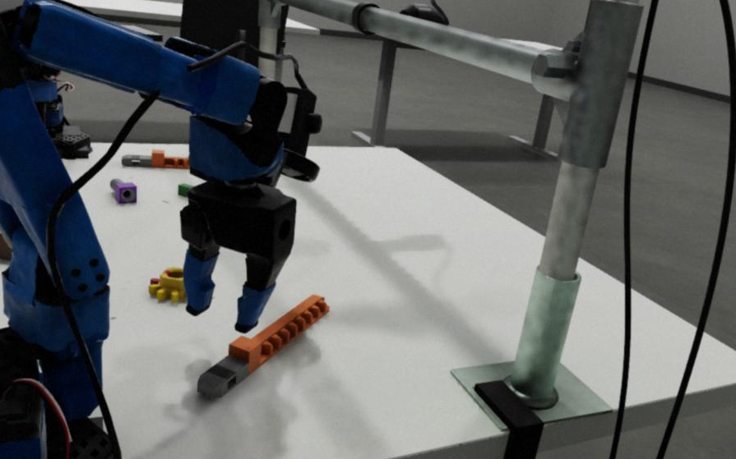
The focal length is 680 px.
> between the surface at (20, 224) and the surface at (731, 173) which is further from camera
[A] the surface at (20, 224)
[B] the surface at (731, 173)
[B] the surface at (731, 173)
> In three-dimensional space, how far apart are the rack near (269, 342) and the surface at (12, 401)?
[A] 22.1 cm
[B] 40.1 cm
[A] 22.1 cm
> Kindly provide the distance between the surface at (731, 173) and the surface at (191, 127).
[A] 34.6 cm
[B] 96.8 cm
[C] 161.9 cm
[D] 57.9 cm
[A] 34.6 cm
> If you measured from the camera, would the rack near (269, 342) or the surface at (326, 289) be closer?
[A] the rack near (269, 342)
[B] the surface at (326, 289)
[A] the rack near (269, 342)
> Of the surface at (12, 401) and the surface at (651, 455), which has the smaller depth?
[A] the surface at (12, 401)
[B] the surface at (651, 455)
[A] the surface at (12, 401)
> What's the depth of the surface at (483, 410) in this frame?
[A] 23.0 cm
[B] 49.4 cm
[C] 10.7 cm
[B] 49.4 cm
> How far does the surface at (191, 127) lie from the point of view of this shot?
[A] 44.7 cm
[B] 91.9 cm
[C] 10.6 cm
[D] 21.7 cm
[A] 44.7 cm
